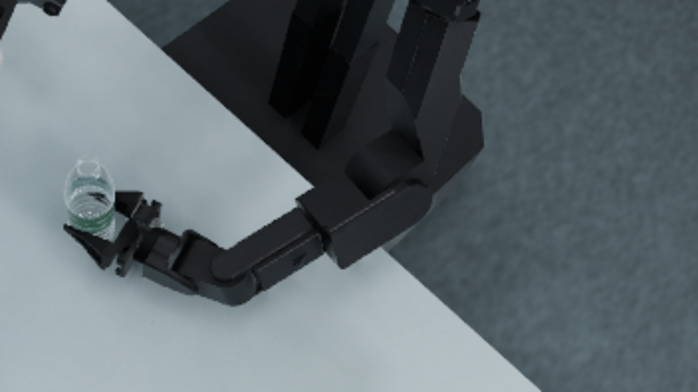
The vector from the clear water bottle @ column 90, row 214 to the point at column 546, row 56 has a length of 1.58 metres.
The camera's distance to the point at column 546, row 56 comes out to 2.72 metres.
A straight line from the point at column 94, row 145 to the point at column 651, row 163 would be 1.54 metres long.
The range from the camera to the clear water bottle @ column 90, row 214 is 1.44 metres.
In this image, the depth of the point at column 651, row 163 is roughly 2.65 metres.
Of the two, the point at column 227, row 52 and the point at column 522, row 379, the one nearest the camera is the point at column 522, row 379.
